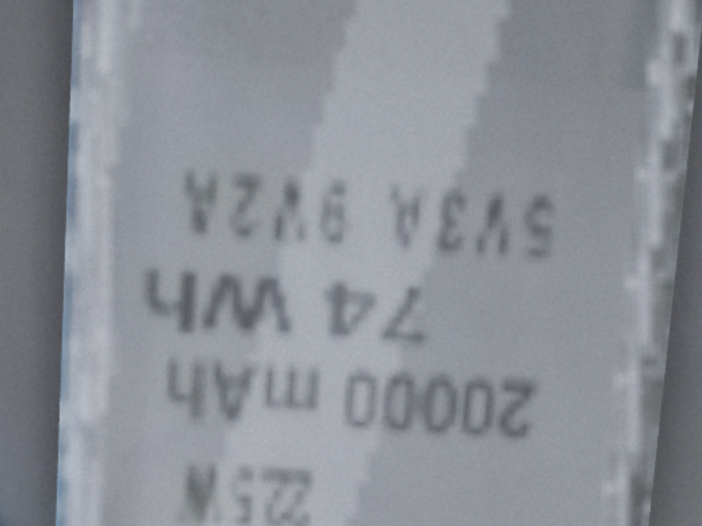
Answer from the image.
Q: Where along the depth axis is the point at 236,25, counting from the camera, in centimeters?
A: 10.4
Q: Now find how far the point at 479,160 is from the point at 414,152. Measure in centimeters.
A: 0.7
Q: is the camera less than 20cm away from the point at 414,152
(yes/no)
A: yes
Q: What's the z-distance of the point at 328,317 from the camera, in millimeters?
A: 107
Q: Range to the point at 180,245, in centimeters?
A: 10.7
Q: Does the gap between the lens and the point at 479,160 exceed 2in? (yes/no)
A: yes
